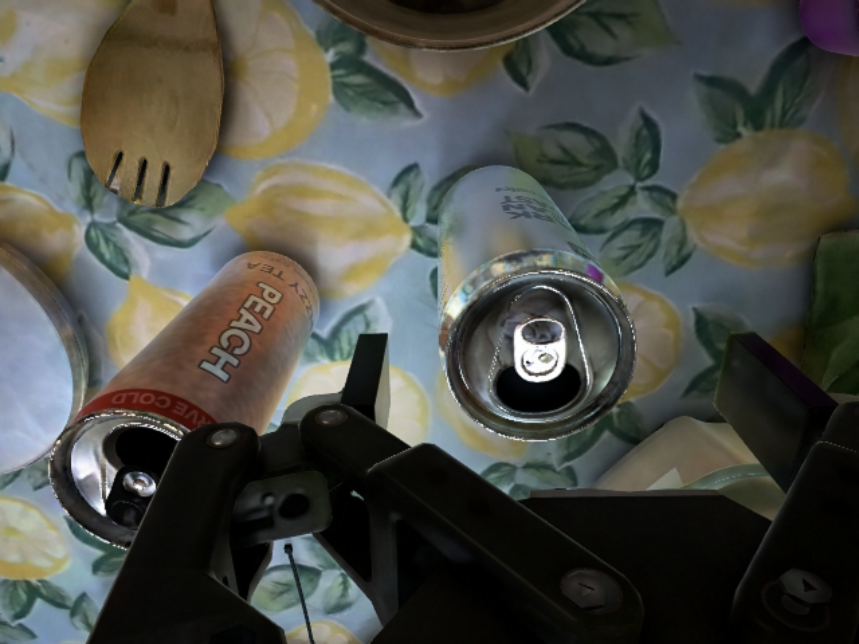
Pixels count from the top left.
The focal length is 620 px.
Euclidean distance to the wooden slotted spoon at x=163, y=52 from fingertips: 22 centimeters.
lateral and vertical gripper move to point x=842, y=113: 16 centimeters to the right, 5 centimeters up.
point x=795, y=275 lateral side vs the fingertips: Right.
fingers to point x=795, y=275 forward along the gripper's pointing direction: 15 centimeters.
Euclidean distance to point x=748, y=4 from fingertips: 21 centimeters.
approach-axis distance from the gripper tips to point x=842, y=113: 15 centimeters.
